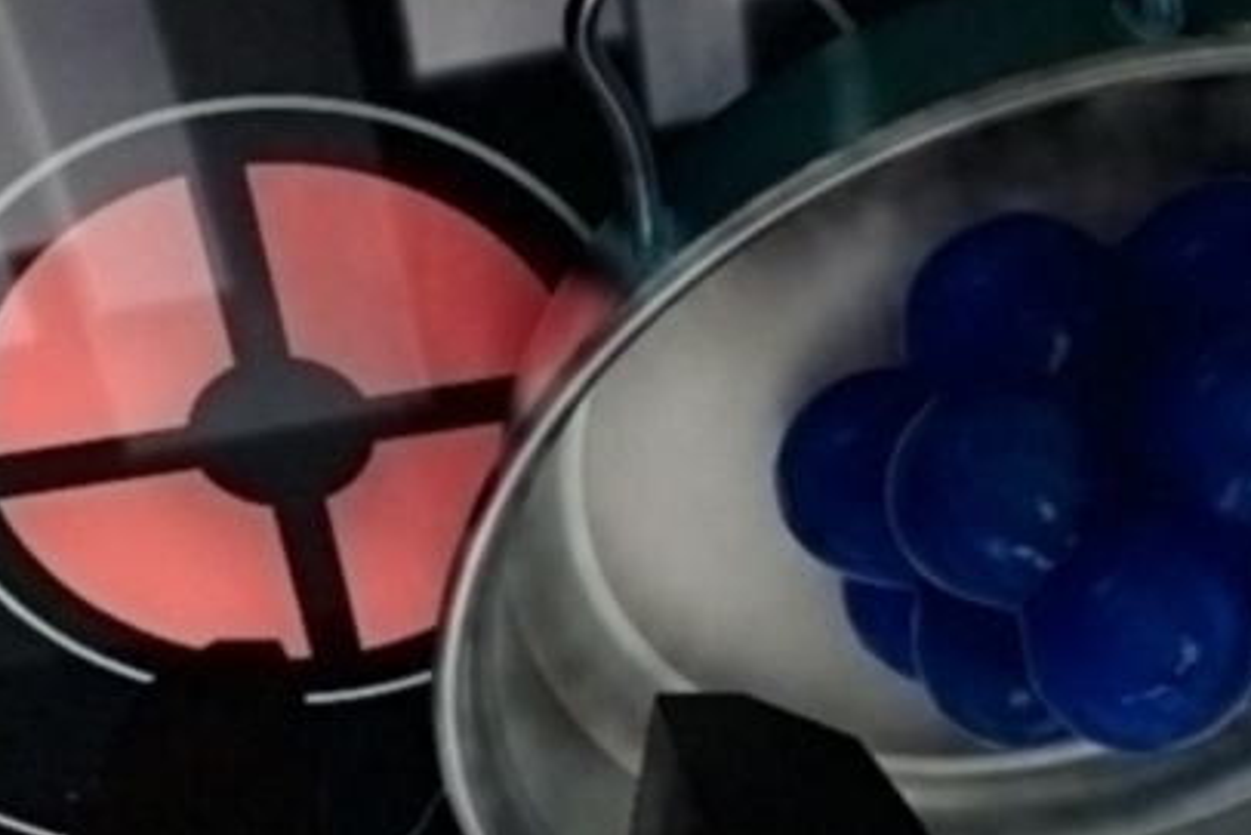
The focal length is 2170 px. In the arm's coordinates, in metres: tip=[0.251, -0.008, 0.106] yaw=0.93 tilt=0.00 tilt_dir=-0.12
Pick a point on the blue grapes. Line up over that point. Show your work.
Blue grapes: at (1079, 571)
Going straight down, the gripper lands at: (472, 650)
Offset right in the image ~ 0.042 m
Offset up in the image ~ 0.011 m
Image right, in the arm's axes = (cos(yaw), sin(yaw)) = (cos(0.93), sin(0.93)) = (0.598, 0.802)
Image up, in the arm's axes = (-sin(yaw), cos(yaw)) = (-0.802, 0.598)
Move = offset right * image right + offset up * image up = 0.042 * (0.598, 0.802) + 0.011 * (-0.802, 0.598) = (0.016, 0.040) m
Goal = tip + move = (0.251, -0.008) + (0.016, 0.040) = (0.267, 0.032) m
Distance to move = sqrt(0.016**2 + 0.040**2) = 0.043 m
Lined up before moving (within 0.02 m)? 0.043 >= 0.02, so no
